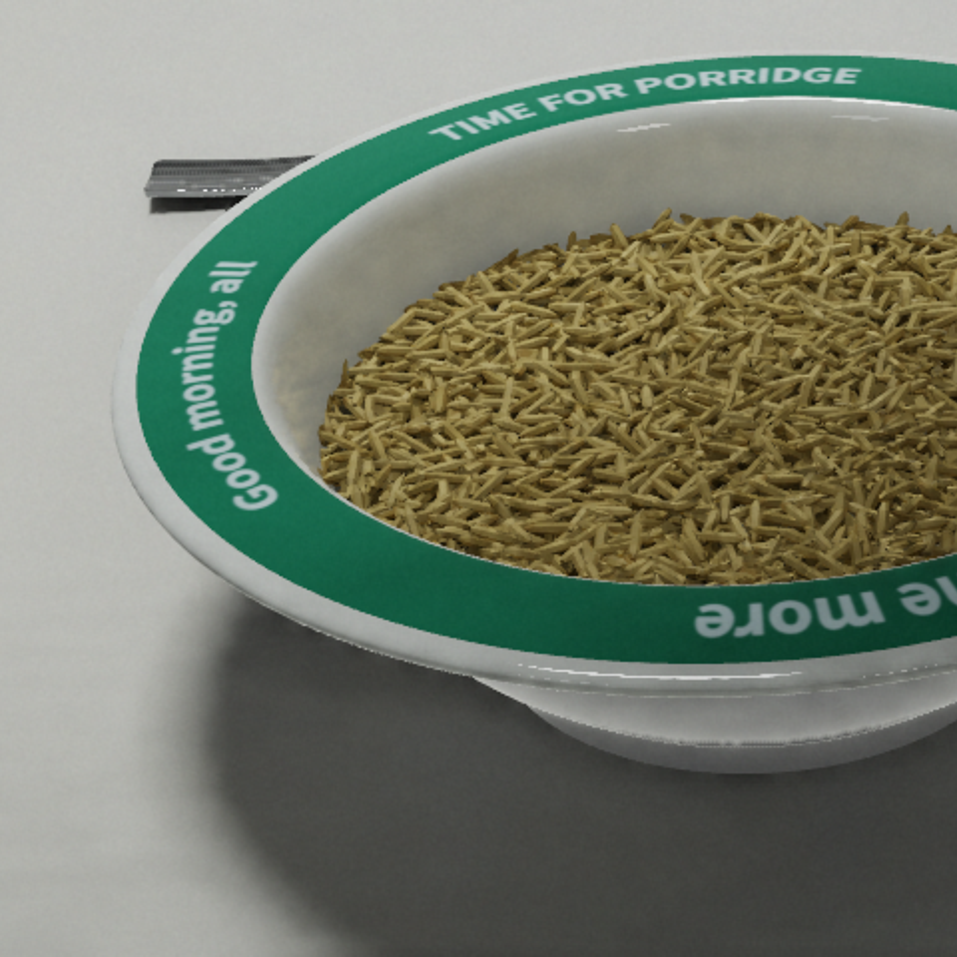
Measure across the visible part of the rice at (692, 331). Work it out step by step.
Actual size ≈ 1.8 cm
Opposite edges: (626, 325), (747, 336)
Size in pixels = √((747 - 626)² + (336 - 325)²) = 121 px
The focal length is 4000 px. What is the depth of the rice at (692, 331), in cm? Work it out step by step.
Depth = focal length · actual size / size in pixels = 4000 · 1.8 / 121 = 59.5 cm
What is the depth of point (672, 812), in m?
0.51
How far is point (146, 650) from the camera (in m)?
0.56
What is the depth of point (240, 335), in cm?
53.2
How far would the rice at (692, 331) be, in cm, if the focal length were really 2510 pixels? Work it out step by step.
Depth = focal length · actual size / size in pixels = 2510 · 1.8 / 121 = 37.3 cm
